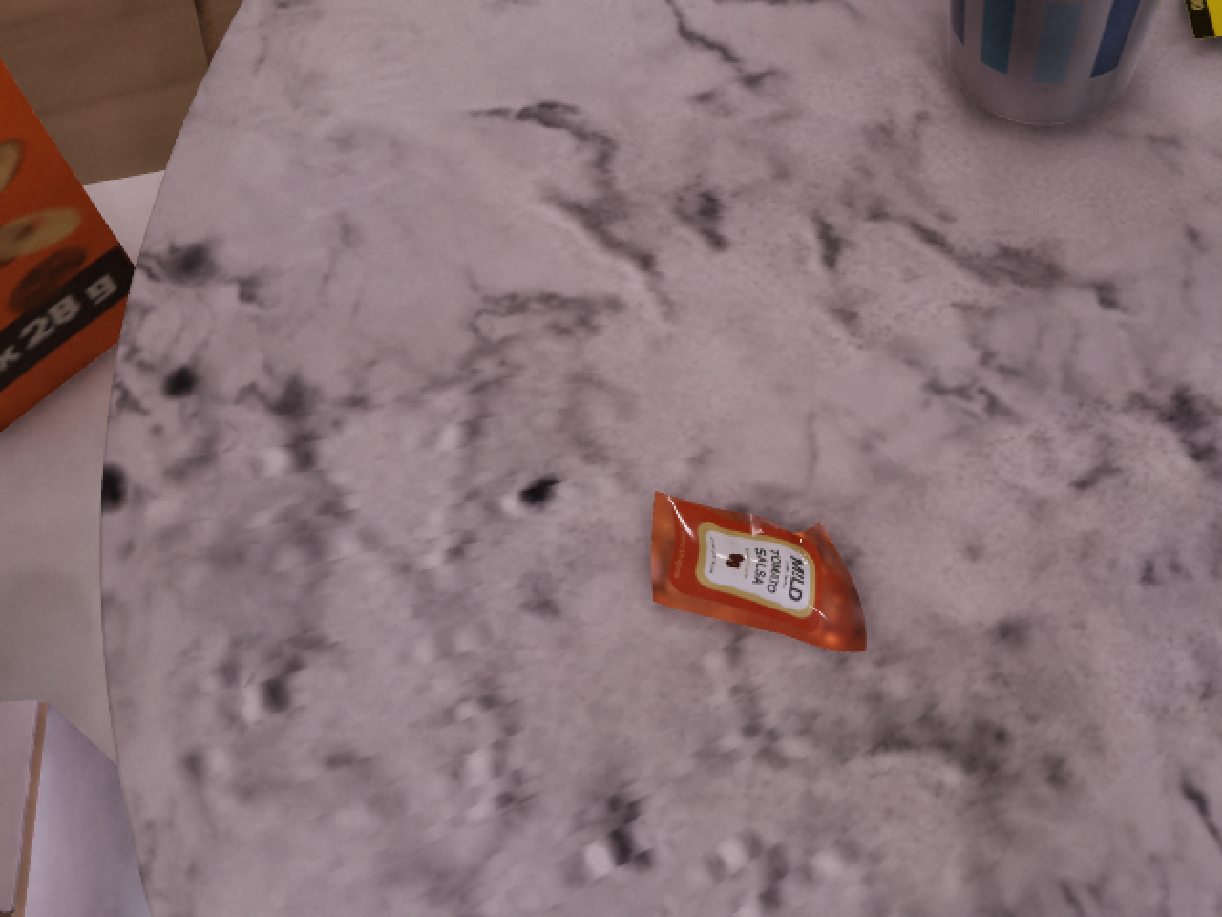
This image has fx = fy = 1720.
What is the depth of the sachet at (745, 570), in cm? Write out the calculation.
True size ~ 6.7 cm
Edge pixels: (651, 553), (857, 592)
Size in pixels = sqrt((857 - 651)**2 + (592 - 553)**2) = 210 px
Distance = focal length * true size / size in pixels = 1720 * 6.7 / 210 = 54.9 cm
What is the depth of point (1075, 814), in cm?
50.6
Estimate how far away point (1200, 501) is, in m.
0.551
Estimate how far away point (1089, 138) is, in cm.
62.4
